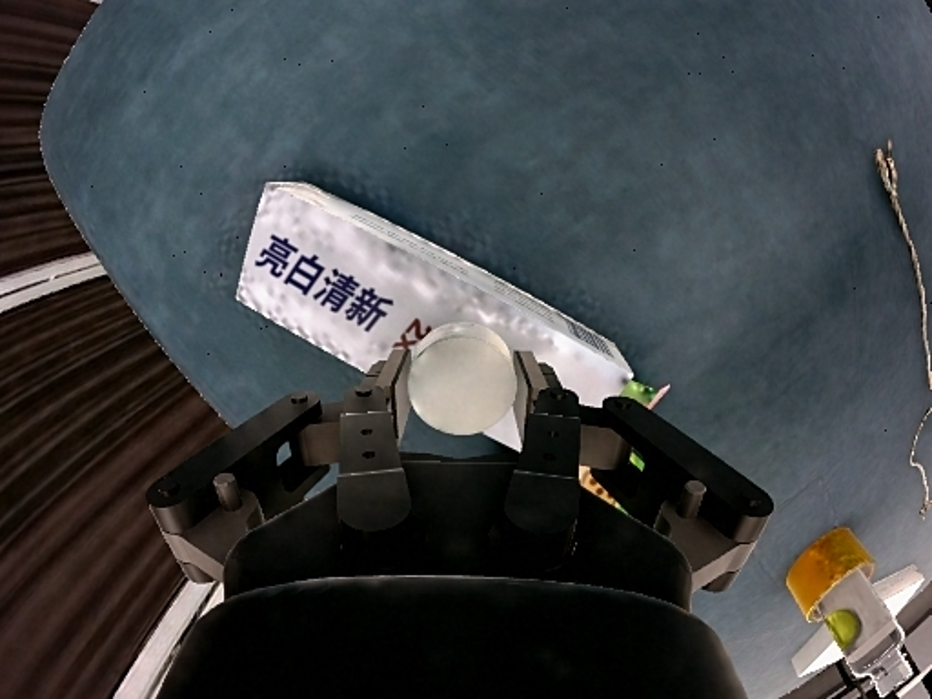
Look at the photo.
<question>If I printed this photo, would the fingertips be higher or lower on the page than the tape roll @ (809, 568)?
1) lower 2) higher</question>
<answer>2</answer>
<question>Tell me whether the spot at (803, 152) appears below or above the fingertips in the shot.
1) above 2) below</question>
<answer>1</answer>
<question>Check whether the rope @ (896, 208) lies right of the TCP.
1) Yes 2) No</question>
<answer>1</answer>
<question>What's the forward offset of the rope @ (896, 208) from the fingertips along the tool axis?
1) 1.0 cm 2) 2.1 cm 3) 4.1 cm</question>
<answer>3</answer>
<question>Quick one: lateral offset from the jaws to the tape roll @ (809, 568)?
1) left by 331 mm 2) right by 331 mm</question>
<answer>2</answer>
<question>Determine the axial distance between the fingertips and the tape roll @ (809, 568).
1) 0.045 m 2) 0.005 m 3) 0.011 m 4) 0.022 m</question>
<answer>4</answer>
